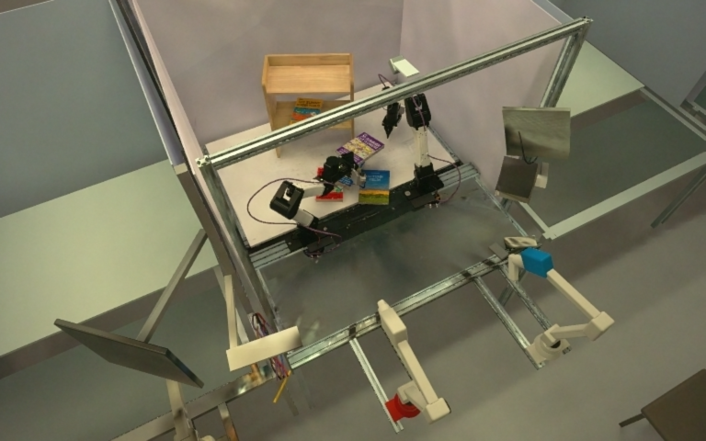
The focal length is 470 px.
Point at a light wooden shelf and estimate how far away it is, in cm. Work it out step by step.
Location: (285, 75)
Endpoints: (263, 92), (353, 91)
Span in the image = √((353 - 263)² + (92 - 91)²) = 90 px
Physical span ≈ 39.7 cm
Depth = focal length × physical span / span in the image = 470 × 39.7 / 90 = 207.3 cm
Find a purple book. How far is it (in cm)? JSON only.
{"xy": [366, 143], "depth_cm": 218.5}
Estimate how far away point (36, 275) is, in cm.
203.4
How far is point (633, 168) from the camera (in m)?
2.353
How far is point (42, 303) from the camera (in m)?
1.957
